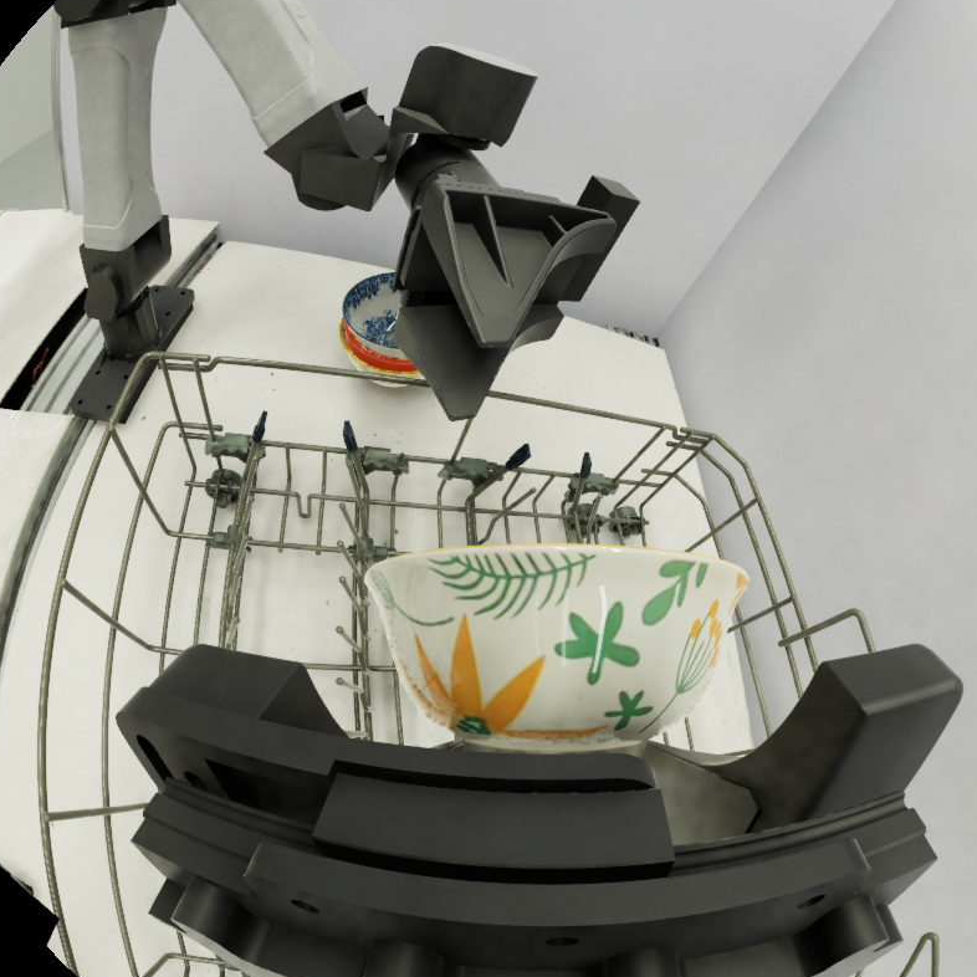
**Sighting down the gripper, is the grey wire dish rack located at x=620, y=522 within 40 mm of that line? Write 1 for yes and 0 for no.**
0

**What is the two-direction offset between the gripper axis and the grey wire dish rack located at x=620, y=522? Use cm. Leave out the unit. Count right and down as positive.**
(7.0, 4.5)

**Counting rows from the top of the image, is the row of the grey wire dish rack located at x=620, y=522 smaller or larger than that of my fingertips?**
smaller

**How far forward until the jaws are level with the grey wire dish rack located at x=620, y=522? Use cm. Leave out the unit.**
31.2

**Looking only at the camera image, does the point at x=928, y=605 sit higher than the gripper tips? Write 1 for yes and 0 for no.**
1

